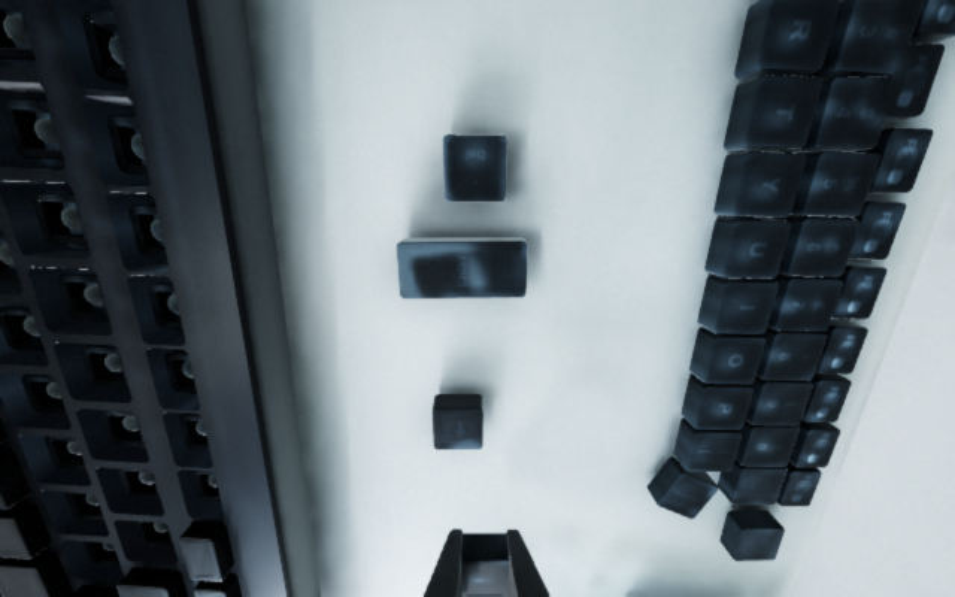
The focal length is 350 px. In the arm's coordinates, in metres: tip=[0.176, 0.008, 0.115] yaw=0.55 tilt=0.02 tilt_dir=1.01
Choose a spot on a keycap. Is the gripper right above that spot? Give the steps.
Keycap: pixel (827, 239)
Going straight down, the gripper lands at: (481, 471)
Gap right in the image ≈ 0.092 m
Gap up in the image ≈ 0.085 m
Image right, in the arm's axes = (cos(yaw), sin(yaw)) = (cos(0.55), sin(0.55)) = (0.853, 0.523)
Image up, in the arm's axes = (-sin(yaw), cos(yaw)) = (-0.523, 0.853)
Move = gap right × image right + gap up × image up = 0.092 × (0.853, 0.523) + 0.085 × (-0.523, 0.853) = (0.034, 0.121) m
New position = tip + move = (0.176, 0.008) + (0.034, 0.121) = (0.210, 0.129) m
Distance to move = √(0.034² + 0.121²) = 0.126 m
Lined up (within 0.02 m)? 0.126 ≥ 0.02, so no
